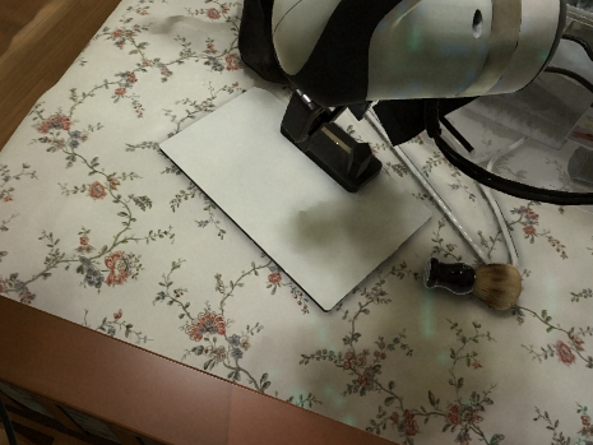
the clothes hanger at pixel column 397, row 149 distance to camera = 79.6cm
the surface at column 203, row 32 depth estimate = 86.4cm
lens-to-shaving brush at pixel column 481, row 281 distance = 67.7cm
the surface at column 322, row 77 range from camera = 33.8cm
